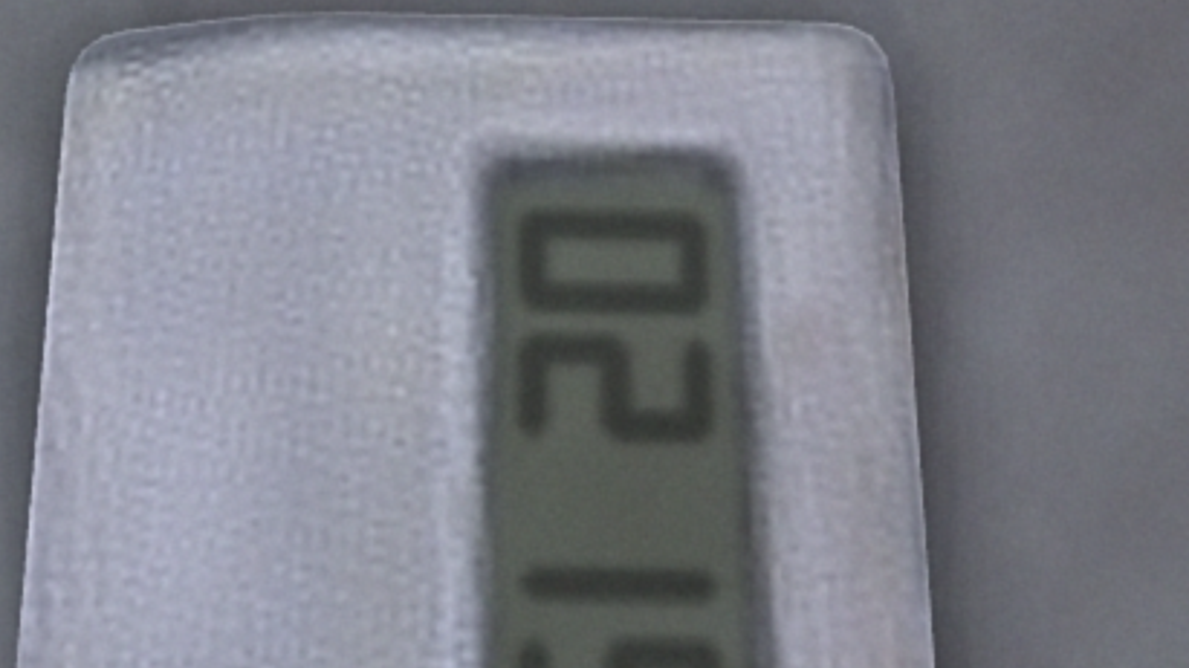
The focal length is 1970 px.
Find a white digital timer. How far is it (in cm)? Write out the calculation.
Pixel: (542, 345)
Opposite edges: (29, 509), (925, 525)
Apparent size = √((925 − 29)² + (525 − 509)²) = 896 px
Real size ≈ 5.2 cm
Depth = focal length × real size / apparent size = 1970 × 5.2 / 896 = 11.4 cm
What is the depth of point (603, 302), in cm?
11.6
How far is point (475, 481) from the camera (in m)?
0.112
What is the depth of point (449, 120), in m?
0.120
